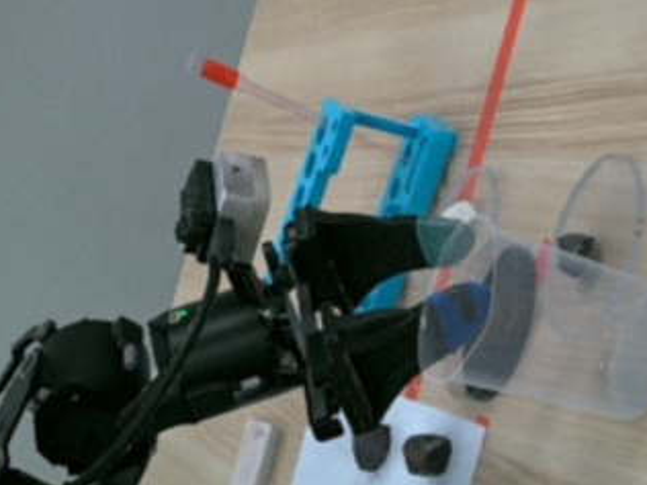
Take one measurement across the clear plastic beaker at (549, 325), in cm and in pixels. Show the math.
True span ≈ 6.4 cm
Opposite edges: (536, 399), (563, 251)
Span in pixels = sqrt((563 - 536)^2 + (399 - 251)^2) = 150 px
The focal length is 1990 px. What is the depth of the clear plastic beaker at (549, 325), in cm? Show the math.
Distance from the camera = focal length * true span / span in pixels = 1990 * 6.4 / 150 = 84.9 cm
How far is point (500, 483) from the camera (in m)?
0.99
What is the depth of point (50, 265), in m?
2.62
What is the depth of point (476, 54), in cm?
120.5
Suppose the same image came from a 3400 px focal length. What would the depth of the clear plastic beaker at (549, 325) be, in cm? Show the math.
Distance from the camera = focal length * true span / span in pixels = 3400 * 6.4 / 150 = 145.1 cm
